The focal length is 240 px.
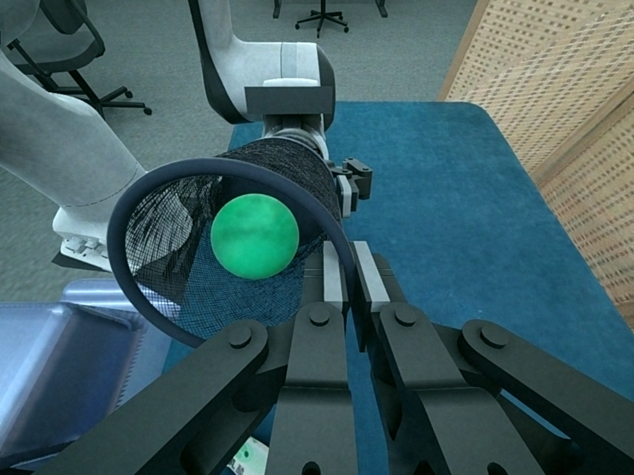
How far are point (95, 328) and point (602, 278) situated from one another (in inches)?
49.13

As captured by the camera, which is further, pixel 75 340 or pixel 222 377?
pixel 75 340

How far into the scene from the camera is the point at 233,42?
29.4cm

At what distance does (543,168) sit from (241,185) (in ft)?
3.69

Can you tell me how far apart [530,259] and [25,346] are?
810 millimetres

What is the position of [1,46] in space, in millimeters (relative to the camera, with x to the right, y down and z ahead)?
(-283, -172, 212)

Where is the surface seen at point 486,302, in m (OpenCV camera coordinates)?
(0.279, 0.107, 0.390)

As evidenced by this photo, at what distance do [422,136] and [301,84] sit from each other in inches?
18.59

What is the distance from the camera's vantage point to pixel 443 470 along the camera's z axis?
0.03 meters

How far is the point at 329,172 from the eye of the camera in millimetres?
158

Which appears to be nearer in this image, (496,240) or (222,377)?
(222,377)

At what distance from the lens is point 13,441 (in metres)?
0.30

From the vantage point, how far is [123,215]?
0.246ft

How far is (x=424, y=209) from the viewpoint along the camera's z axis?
0.49 m

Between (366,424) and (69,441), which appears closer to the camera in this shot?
(366,424)

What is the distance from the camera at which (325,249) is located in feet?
0.29

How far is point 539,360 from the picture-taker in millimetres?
49
